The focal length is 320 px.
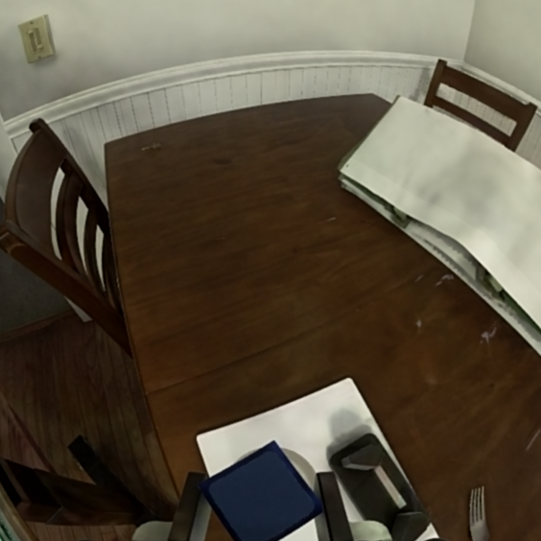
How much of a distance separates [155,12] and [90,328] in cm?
124.5

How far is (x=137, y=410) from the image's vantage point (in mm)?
1051

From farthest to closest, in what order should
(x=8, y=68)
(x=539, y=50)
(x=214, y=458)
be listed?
(x=539, y=50) > (x=8, y=68) > (x=214, y=458)

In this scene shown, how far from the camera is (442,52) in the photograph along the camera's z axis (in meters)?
1.056

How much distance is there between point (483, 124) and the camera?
0.895 m

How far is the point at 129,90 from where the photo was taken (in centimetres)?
73.6

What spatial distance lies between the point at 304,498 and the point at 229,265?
1.428 feet

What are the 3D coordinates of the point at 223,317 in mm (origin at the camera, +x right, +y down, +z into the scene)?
(-65, 65, 445)

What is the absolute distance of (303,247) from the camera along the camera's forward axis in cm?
53.2

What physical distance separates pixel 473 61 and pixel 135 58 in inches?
56.74

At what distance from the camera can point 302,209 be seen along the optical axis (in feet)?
1.959

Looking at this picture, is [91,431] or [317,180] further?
[91,431]

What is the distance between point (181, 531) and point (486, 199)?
0.545 meters

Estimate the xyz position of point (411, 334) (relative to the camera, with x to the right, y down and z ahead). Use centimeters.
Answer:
(20.1, 9.1, 42.4)

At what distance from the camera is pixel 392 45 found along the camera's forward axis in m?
0.962

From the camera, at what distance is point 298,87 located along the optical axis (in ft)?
3.173

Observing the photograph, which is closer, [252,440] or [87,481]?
[252,440]
